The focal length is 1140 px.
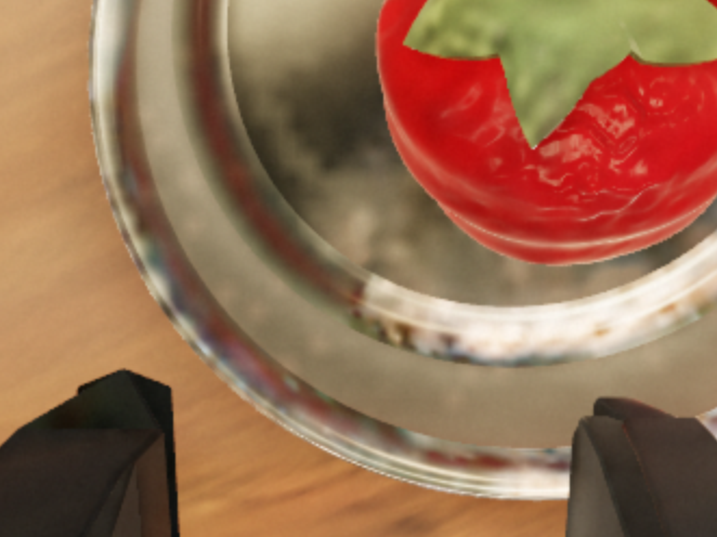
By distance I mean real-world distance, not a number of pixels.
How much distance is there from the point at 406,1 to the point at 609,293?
0.059 metres

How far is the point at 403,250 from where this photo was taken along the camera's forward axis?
0.500 feet

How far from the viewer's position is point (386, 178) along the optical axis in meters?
0.148

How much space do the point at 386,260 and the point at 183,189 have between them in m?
0.033

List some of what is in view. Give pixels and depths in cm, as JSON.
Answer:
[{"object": "red strawberry", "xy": [516, 16], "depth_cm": 10.2}]

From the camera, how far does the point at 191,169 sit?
138 mm

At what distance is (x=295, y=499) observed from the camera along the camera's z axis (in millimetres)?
171

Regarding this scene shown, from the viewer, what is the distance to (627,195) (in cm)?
10.3

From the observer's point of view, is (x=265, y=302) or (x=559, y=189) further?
(x=265, y=302)

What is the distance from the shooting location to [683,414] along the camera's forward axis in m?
0.138

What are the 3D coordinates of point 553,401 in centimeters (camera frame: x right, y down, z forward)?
(2.5, 1.7, 14.6)

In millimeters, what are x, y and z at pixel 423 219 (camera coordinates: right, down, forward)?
(9, -6, 151)

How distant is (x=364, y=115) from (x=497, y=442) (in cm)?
4.4

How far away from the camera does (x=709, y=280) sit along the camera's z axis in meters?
0.153

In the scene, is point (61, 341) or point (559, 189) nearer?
point (559, 189)

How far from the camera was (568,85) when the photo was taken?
0.100 m

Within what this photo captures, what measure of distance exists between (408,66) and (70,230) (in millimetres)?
62
